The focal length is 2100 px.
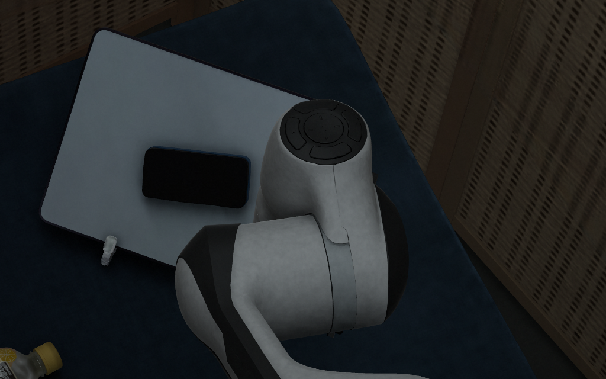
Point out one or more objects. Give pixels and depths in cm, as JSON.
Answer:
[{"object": "stand", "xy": [110, 247], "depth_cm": 223.7}]

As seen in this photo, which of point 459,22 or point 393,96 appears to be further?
point 393,96

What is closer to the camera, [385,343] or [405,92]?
[385,343]

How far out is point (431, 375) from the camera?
7.386 ft

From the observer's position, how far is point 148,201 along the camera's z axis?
2.23 m

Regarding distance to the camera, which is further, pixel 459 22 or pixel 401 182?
pixel 459 22

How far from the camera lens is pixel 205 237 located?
64.41 inches

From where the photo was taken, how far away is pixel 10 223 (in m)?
2.29

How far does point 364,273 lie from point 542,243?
4.282ft

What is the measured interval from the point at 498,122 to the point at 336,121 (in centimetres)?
119.5

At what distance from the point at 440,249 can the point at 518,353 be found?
14.8 centimetres

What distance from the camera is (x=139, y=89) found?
87.34 inches

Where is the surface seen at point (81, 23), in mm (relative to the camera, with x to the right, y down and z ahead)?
(-329, -245, 3114)

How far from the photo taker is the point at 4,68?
309.0 centimetres

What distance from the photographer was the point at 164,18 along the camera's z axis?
3.23 m

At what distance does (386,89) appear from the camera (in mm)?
3004

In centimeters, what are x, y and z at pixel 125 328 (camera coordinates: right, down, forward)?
(-19.0, 14.9, 224.6)

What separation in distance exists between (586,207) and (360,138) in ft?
3.78
